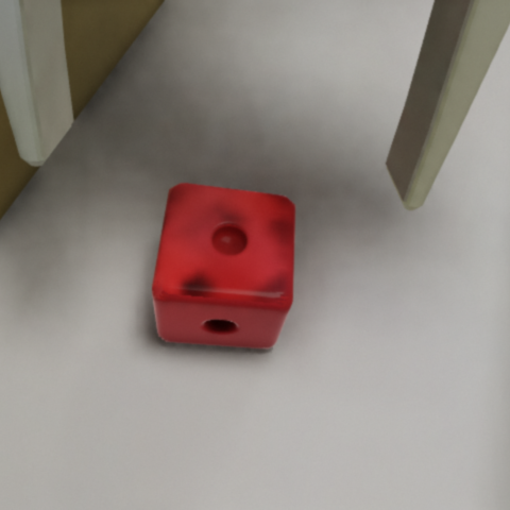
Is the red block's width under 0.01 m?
no
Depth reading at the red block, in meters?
roughly 0.129 m
